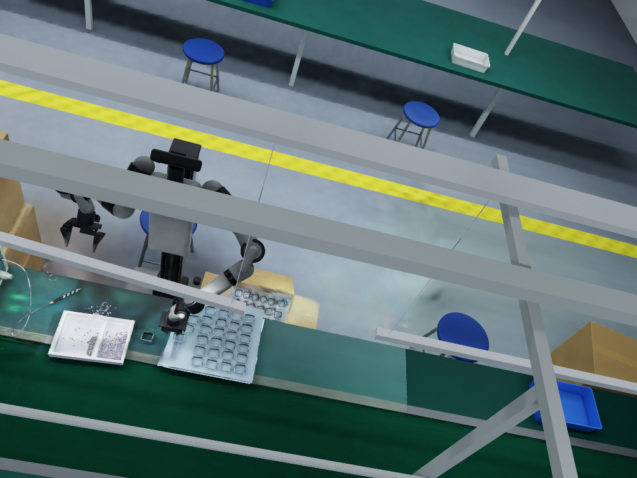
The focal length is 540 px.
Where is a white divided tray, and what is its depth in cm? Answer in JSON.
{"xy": [76, 321], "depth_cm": 211.7}
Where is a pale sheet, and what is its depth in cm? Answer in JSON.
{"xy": [181, 358], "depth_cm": 210.6}
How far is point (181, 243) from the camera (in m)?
2.23
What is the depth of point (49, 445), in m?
1.84
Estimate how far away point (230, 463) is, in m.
1.96
